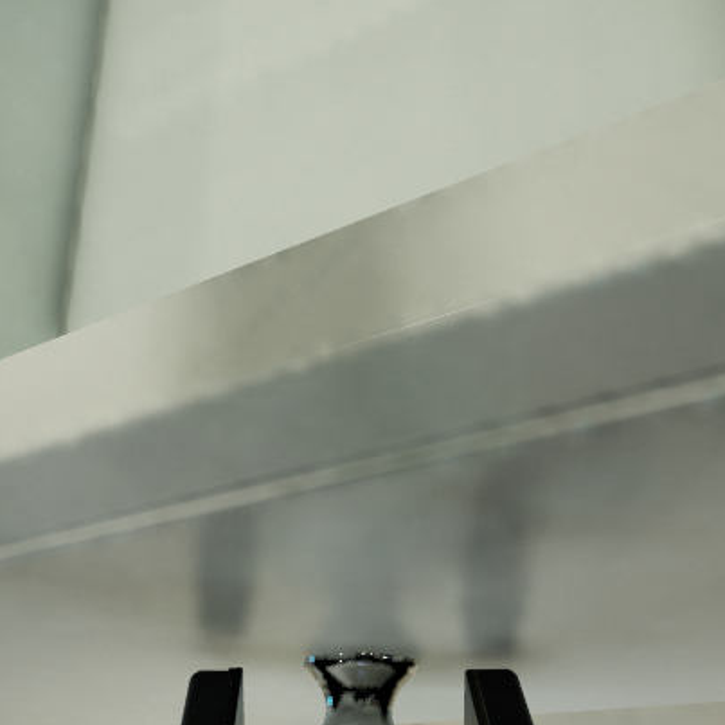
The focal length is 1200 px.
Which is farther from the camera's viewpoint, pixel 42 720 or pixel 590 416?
pixel 42 720

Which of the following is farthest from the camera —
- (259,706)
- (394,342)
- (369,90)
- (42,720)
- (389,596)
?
(369,90)

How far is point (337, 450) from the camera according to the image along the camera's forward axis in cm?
9.7

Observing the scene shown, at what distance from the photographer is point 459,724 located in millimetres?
1059

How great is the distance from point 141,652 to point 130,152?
0.192m

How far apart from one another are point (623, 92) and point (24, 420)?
159 millimetres

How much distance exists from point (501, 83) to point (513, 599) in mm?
145

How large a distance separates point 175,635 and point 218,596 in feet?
0.086

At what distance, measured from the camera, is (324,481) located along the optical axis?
3.97 inches

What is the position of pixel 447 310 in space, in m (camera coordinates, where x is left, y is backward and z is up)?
(-0.006, -0.082, 0.004)

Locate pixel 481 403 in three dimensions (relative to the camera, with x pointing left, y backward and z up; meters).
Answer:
(-0.009, -0.088, -0.003)

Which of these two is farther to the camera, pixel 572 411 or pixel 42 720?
pixel 42 720

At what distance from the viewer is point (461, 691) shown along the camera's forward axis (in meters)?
0.201

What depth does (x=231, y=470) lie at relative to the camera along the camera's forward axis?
10.3 centimetres

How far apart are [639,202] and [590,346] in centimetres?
1.1

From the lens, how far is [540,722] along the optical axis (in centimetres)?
101.3

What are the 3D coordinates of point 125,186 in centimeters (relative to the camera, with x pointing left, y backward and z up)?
(6.6, -33.0, 4.9)

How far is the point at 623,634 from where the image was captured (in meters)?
0.155

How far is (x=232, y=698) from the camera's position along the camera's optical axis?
0.535 feet

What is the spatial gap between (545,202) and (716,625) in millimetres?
86

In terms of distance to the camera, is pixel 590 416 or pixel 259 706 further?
pixel 259 706

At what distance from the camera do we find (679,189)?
0.243 ft

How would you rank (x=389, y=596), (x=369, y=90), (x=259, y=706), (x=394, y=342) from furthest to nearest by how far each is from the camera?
(x=369, y=90) > (x=259, y=706) > (x=389, y=596) > (x=394, y=342)
